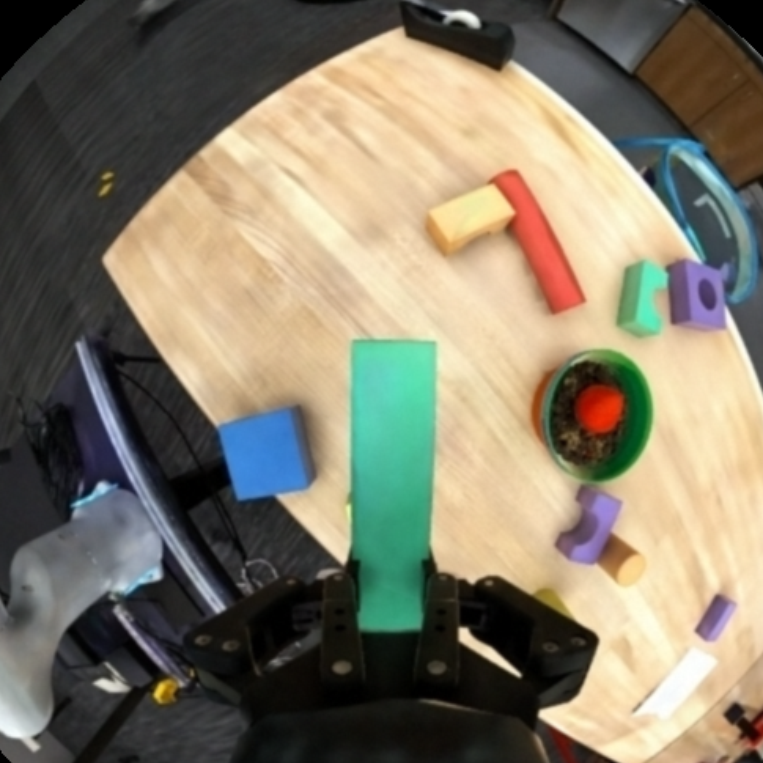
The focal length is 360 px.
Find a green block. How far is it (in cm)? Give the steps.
Location: (389, 556)
Opposite edges: (350, 484), (432, 484)
Span in pixels = 432 − 350 = 82 px
Physical span ≈ 3.6 cm
Distance from the camera = focal length × physical span ÷ span in pixels = 360 × 3.6 ÷ 82 = 15.8 cm
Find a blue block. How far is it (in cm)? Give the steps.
Location: (258, 455)
Opposite edges: (258, 413), (278, 493)
Span in pixels = √((278 − 258)² + (493 − 413)²) = 82 px
Physical span ≈ 7.5 cm
Distance from the camera = focal length × physical span ÷ span in pixels = 360 × 7.5 ÷ 82 = 32.9 cm
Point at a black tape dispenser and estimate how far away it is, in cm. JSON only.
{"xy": [434, 25], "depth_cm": 25.1}
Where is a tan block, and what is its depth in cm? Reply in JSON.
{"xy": [442, 222], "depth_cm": 28.4}
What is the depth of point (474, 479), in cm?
34.5
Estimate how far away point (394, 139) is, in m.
0.310
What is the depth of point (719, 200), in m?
0.390
